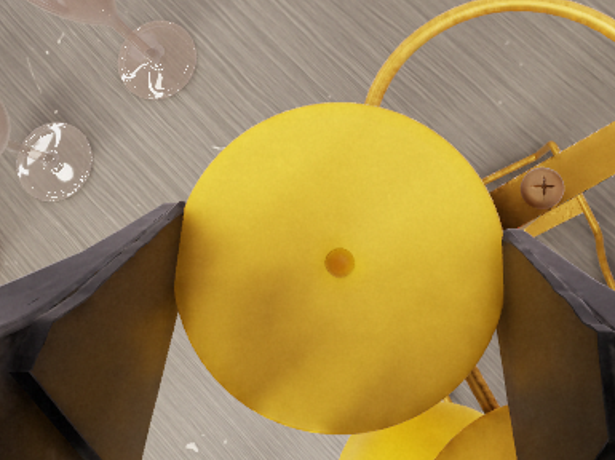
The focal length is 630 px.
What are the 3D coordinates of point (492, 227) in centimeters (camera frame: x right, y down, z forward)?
(4.2, -0.1, 14.2)

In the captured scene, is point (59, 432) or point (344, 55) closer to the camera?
point (59, 432)

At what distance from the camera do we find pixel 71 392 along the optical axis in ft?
0.308

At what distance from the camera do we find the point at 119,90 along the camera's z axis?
0.552m

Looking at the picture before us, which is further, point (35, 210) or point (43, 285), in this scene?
point (35, 210)

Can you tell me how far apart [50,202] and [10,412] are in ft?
1.660

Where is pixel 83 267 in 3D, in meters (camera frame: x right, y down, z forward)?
(-0.037, 0.006, 0.106)

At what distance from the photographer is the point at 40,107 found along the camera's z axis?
0.564 metres

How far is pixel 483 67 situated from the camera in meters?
0.495

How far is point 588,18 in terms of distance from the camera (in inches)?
6.12

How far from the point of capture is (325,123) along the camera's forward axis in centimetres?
14.9

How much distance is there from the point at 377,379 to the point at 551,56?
1.396 feet

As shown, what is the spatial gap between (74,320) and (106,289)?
0.038ft

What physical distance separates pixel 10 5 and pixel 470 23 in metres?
0.410

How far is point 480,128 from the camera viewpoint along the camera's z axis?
49.1 cm

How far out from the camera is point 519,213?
158 millimetres

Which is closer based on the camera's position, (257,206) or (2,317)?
(2,317)
